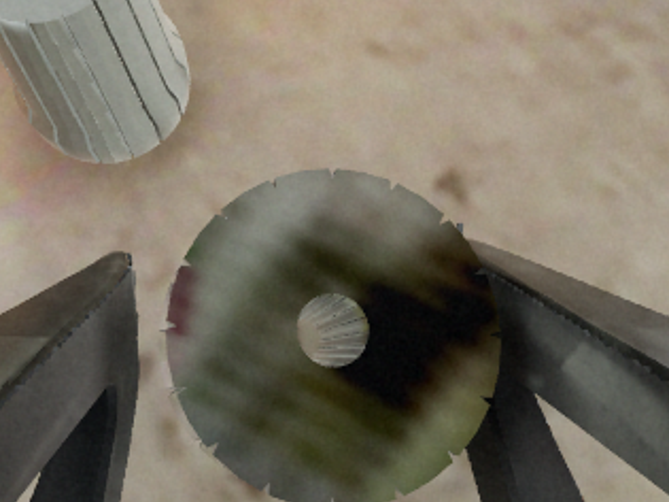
The 3D distance between the point at x=56, y=15 and the ribbed tapered cylinder at x=228, y=305 comes to 48mm.
Measured from the camera, the point at x=351, y=471 is 64mm away.
The camera sees the ribbed tapered cylinder at x=228, y=305 at a depth of 65mm.
The scene depth at the point at x=56, y=15 is 82mm.
As far as I can tell, the point at x=94, y=481 is 72mm from the camera.
Measured point to point, the point at x=321, y=475 and the point at x=253, y=254 are 22mm apart.
